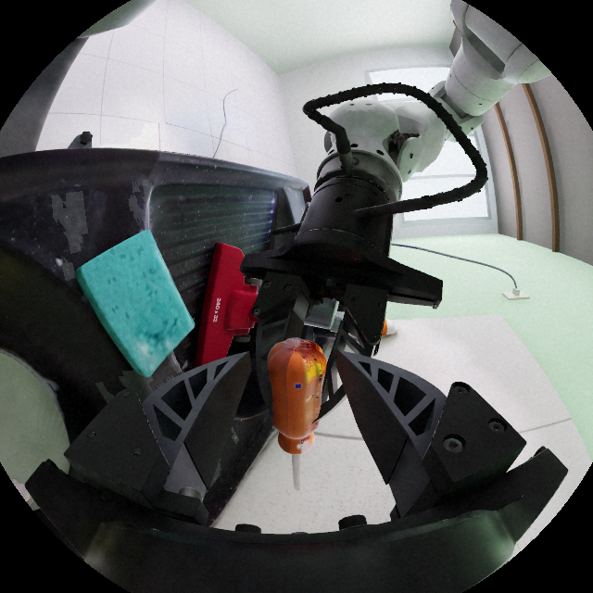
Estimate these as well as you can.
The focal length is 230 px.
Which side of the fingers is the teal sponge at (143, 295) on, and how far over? 5.9 inches to the left
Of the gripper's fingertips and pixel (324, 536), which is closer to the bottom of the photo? pixel (324, 536)
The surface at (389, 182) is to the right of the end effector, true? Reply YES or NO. YES
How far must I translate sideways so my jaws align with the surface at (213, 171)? 4.7 inches to the left
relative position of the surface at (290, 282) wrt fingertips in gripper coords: 0.0 inches to the left, 1.5 inches up, 1.6 inches forward
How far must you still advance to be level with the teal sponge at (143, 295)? 3.6 inches
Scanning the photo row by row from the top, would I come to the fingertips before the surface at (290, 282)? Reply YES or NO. NO
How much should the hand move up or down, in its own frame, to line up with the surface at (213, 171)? 6.9 inches up
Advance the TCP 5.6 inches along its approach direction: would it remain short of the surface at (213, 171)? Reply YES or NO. YES
